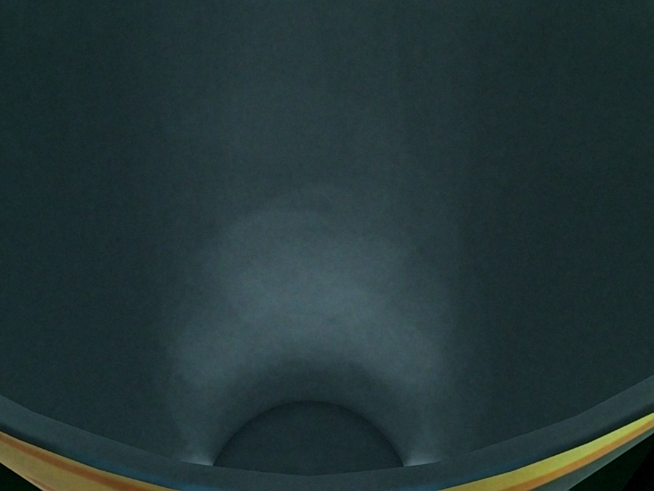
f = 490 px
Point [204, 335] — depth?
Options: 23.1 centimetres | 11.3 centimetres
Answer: 11.3 centimetres
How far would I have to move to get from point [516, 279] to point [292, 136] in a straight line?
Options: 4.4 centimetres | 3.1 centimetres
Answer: 4.4 centimetres
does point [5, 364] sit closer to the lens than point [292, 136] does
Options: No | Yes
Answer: Yes
